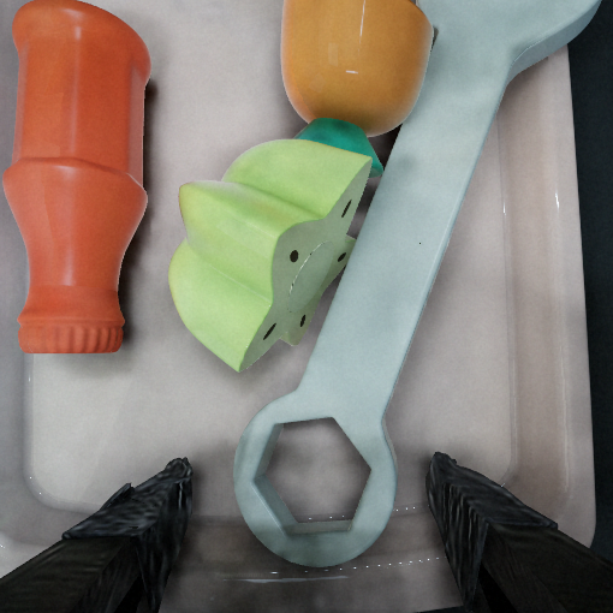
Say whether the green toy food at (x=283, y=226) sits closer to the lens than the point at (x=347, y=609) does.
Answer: yes
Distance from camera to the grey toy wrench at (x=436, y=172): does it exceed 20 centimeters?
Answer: no
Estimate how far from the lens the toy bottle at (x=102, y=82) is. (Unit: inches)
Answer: 3.7 inches
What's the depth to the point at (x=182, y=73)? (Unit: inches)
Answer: 4.6 inches
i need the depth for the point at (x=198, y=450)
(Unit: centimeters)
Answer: 11.0 centimeters
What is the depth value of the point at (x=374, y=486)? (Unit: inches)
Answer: 3.6 inches
